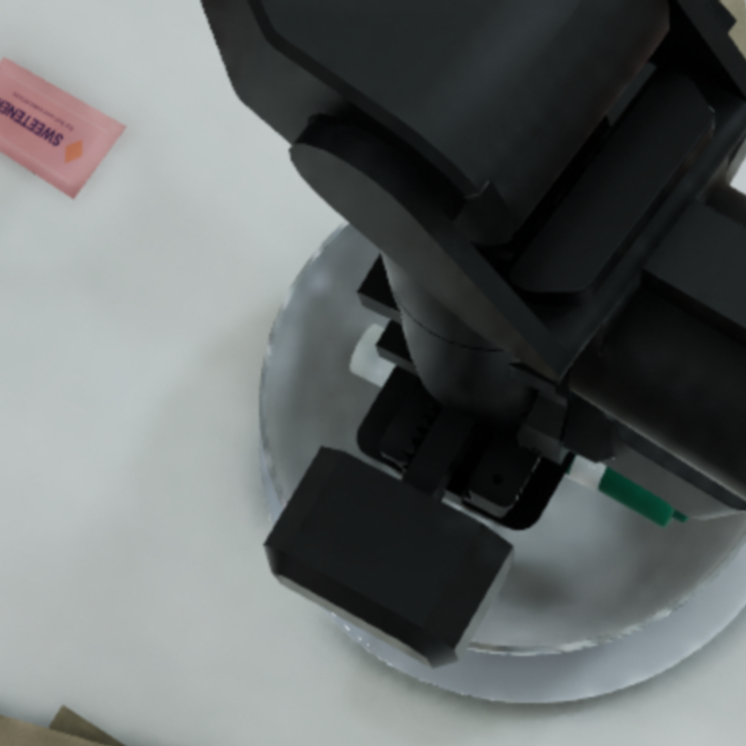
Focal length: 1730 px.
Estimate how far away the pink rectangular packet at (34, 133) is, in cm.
72.4
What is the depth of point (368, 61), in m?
0.320
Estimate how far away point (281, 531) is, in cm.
49.2
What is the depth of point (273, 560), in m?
0.492
